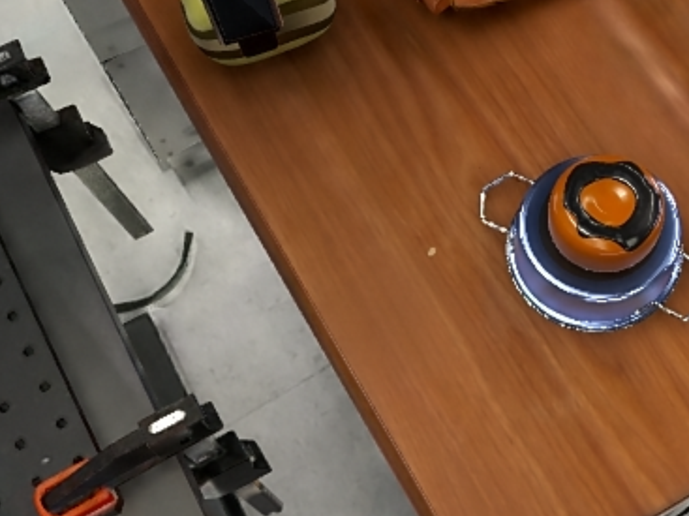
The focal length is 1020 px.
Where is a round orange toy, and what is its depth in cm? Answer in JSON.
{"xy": [612, 211], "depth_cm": 52.1}
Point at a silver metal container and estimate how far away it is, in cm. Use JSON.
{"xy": [620, 291], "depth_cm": 53.3}
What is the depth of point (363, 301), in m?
0.569
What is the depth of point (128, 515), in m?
0.581
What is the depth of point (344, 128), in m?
0.602
